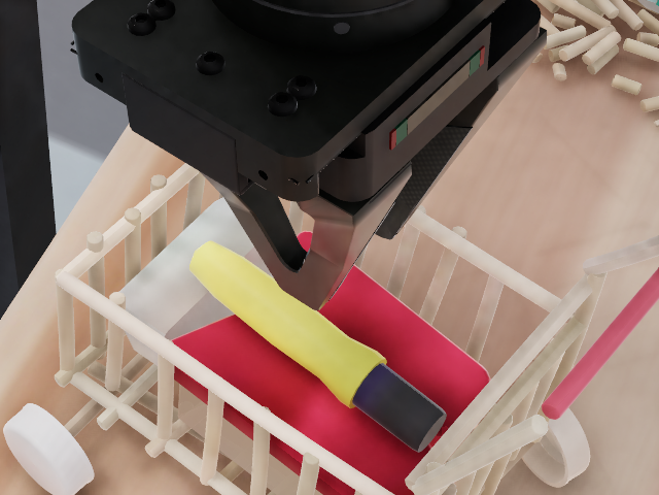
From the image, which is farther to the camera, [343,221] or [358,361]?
[358,361]

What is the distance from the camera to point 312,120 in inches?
12.76

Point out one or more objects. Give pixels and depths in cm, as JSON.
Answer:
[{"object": "loose stick", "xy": [601, 63], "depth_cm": 63.4}, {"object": "stick cart", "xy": [62, 461], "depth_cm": 49.8}]

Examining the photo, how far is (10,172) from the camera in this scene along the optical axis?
82.2cm

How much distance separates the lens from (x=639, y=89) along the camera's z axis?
24.82 inches

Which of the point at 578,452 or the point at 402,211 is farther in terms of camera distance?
the point at 578,452

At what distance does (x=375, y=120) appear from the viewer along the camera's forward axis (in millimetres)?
332

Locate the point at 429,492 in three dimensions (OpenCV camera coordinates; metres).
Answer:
(0.024, 0.059, 0.395)

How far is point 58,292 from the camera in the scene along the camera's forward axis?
1.549 feet

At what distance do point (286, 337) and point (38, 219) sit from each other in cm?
45.3

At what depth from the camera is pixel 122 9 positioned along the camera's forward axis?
346 millimetres

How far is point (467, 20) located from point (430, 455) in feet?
0.377

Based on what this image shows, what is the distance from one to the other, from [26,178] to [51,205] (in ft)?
0.188

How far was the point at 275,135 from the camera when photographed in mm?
322

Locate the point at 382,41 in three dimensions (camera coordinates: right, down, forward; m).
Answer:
(0.011, -0.042, 0.337)

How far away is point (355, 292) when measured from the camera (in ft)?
1.602

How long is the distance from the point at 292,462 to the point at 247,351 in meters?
0.035

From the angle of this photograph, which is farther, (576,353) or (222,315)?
(222,315)
